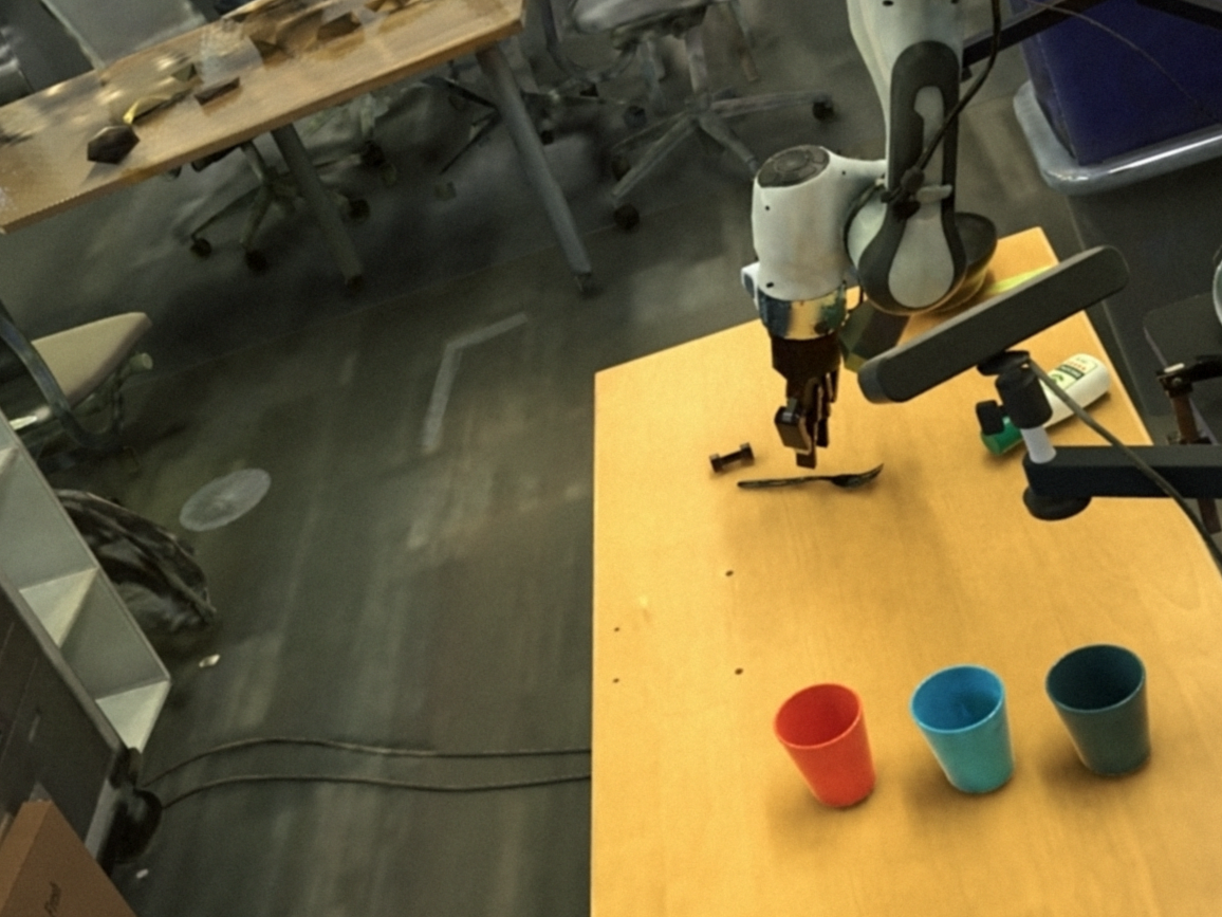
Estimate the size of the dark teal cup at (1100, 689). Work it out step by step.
True size ≈ 10.4 cm
Endpoints: (1079, 647), (1139, 766)
Apparent size = √((1139 − 1079)² + (766 − 647)²) = 133 px
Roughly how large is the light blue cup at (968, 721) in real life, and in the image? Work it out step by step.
True size ≈ 10.4 cm
Endpoints: (942, 669), (999, 784)
Apparent size = √((999 − 942)² + (784 − 669)²) = 128 px
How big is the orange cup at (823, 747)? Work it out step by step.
True size ≈ 10.3 cm
Endpoints: (811, 685), (835, 805)
Apparent size = √((835 − 811)² + (805 − 685)²) = 122 px
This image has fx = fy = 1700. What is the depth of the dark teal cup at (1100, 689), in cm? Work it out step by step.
Depth = focal length × true size / apparent size = 1700 × 10.4 / 133 = 132.9 cm
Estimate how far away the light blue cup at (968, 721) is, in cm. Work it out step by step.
Depth = focal length × true size / apparent size = 1700 × 10.4 / 128 = 138.1 cm
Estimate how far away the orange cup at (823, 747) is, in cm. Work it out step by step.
Depth = focal length × true size / apparent size = 1700 × 10.3 / 122 = 143.5 cm
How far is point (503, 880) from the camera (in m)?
2.631
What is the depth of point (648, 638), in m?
1.753
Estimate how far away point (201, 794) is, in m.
3.111
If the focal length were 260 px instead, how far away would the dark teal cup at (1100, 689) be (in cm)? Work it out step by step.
Depth = focal length × true size / apparent size = 260 × 10.4 / 133 = 20.3 cm
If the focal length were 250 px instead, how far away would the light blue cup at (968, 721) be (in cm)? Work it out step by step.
Depth = focal length × true size / apparent size = 250 × 10.4 / 128 = 20.3 cm
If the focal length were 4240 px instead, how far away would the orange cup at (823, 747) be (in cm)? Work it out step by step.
Depth = focal length × true size / apparent size = 4240 × 10.3 / 122 = 358.0 cm
